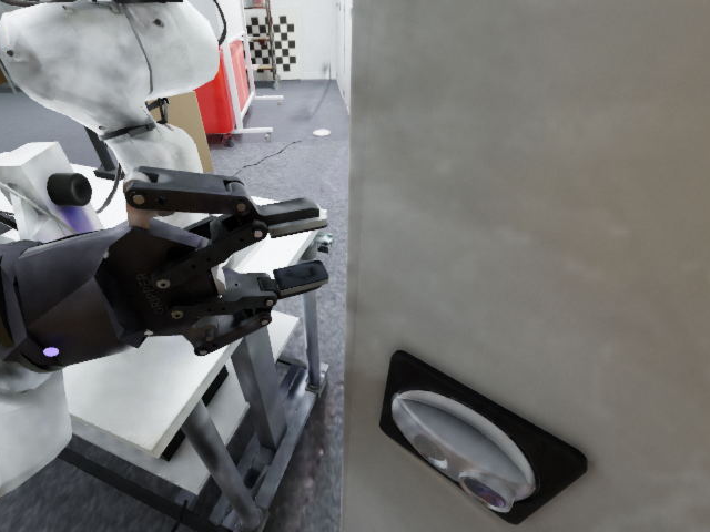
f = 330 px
The point at 565,268 has a depth from the camera of 103 mm.
Comparing the point at 525,406 with the point at 604,143, the object at greater depth is the point at 525,406.
Given the point at 139,227 and the point at 589,394, the farther one from the lens is the point at 139,227.
From the lens, the point at 221,341 is about 229 mm away.
